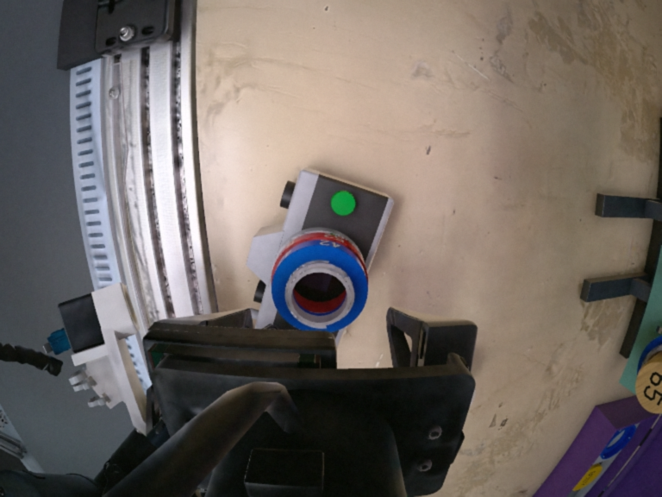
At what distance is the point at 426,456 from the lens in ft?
0.325

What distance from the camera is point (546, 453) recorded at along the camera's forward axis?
0.366 metres

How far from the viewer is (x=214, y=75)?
0.742 feet

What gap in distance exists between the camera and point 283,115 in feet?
0.778

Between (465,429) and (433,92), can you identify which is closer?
(433,92)

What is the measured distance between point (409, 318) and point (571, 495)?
655 millimetres

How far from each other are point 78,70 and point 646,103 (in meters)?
0.579

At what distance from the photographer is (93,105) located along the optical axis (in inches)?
8.93

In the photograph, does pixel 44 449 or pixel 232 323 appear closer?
pixel 232 323

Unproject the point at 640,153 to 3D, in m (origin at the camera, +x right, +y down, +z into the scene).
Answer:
(0.334, -0.103, 0.242)

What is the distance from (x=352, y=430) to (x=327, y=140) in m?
0.210

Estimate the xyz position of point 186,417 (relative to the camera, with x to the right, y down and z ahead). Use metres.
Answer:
(-0.048, 0.056, 0.095)

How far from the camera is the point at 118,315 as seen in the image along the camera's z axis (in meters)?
0.162

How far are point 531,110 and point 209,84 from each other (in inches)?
10.51

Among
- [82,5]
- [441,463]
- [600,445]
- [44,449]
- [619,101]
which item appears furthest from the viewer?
[44,449]

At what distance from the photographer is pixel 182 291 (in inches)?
11.08

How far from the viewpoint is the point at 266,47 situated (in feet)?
0.725
